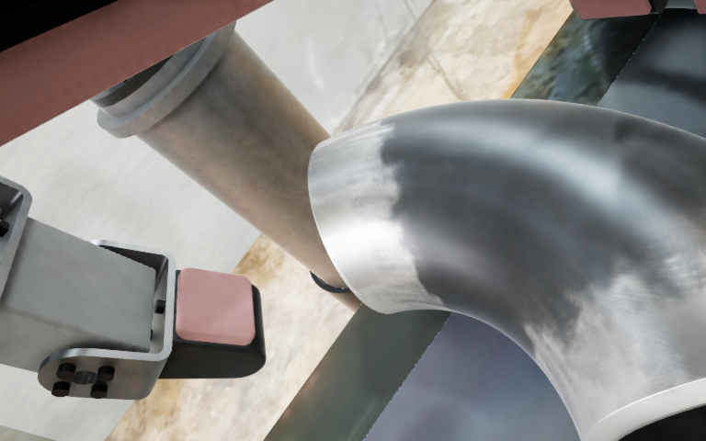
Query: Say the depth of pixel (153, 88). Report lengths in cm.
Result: 46.1 cm.
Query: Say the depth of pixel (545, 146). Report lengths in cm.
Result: 20.2 cm.
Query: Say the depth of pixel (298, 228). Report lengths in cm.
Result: 61.2 cm.
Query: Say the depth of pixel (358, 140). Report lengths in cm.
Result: 27.3 cm.
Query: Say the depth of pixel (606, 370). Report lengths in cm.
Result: 15.9 cm.
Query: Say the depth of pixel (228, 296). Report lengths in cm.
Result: 14.4 cm.
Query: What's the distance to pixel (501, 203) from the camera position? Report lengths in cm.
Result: 20.4 cm.
